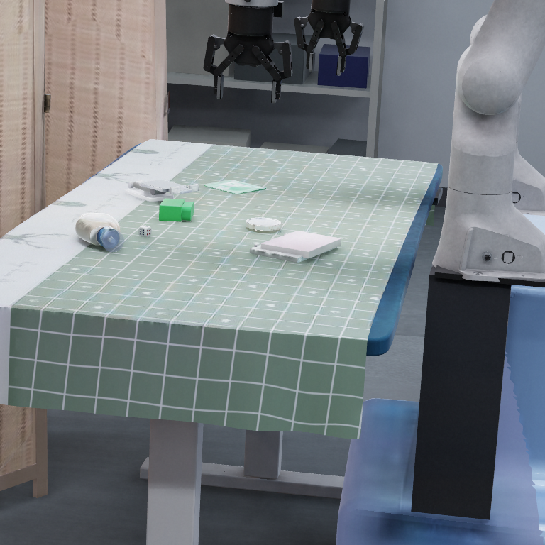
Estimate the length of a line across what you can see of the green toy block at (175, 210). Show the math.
Actual span ≈ 6.6 cm
Edges: (158, 210), (193, 210)
Span in pixels = 193 - 158 = 35 px
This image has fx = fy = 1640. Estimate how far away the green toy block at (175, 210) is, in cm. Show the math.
Distance = focal length × actual span / span in pixels = 1640 × 6.6 / 35 = 309.3 cm
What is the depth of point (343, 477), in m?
3.793
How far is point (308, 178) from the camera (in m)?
3.507
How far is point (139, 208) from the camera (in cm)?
313.2
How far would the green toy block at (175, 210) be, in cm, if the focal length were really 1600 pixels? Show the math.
Distance = focal length × actual span / span in pixels = 1600 × 6.6 / 35 = 301.7 cm
